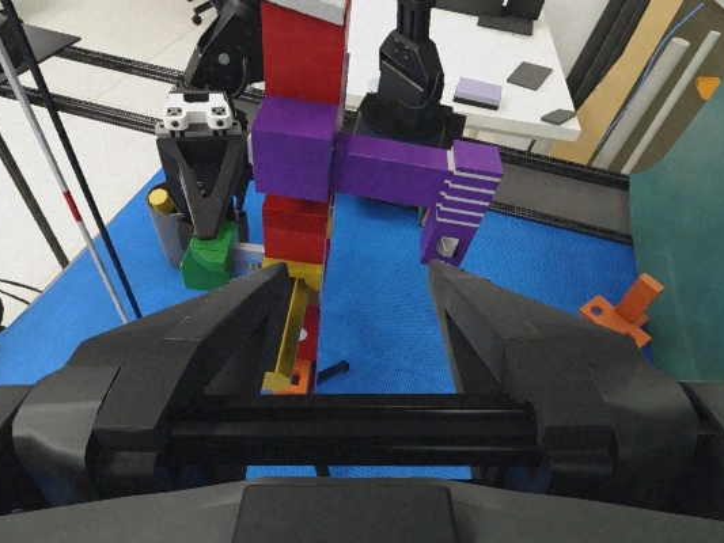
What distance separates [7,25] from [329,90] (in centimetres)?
87.1

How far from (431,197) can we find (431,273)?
42mm

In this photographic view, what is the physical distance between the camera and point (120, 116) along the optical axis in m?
0.715

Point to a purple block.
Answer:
(359, 171)

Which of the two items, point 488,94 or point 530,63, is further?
point 530,63

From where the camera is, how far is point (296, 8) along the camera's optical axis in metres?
0.156

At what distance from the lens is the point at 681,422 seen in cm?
7.7

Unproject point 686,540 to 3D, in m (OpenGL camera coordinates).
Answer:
(0.044, -0.036, -0.063)

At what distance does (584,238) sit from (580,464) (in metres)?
0.655

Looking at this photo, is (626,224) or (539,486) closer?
(539,486)

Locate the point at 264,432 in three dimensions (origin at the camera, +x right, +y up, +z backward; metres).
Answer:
(-0.018, -0.030, -0.086)

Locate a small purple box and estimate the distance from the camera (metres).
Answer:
(467, 91), 0.924 metres

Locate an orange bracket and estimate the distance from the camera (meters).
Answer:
[628, 310], 0.453 meters

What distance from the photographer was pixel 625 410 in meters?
0.079

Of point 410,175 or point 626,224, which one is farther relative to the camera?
point 626,224

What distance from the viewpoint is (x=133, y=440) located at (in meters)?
0.077

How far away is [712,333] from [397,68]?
1.578 ft

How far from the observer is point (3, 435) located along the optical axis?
0.084 meters

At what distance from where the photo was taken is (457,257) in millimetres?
210

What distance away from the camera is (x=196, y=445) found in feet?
0.286
